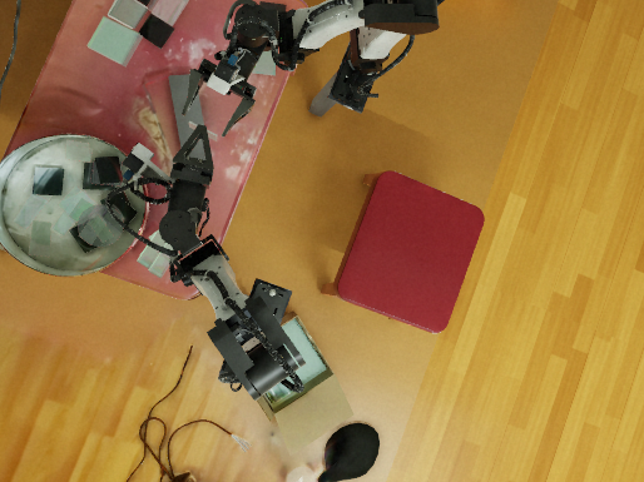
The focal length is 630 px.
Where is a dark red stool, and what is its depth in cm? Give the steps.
Position in the image: (420, 269)
Edge pixels: (381, 315), (429, 185)
Apparent span = √((429 - 381)² + (315 - 185)²) = 139 px
Actual span ≈ 36.1 cm
Distance = focal length × actual span / apparent span = 630 × 36.1 / 139 = 163.6 cm
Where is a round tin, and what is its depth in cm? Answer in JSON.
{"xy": [43, 154], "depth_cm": 120.4}
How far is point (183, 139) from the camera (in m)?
1.257
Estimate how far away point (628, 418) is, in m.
2.156
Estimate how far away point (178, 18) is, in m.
1.281
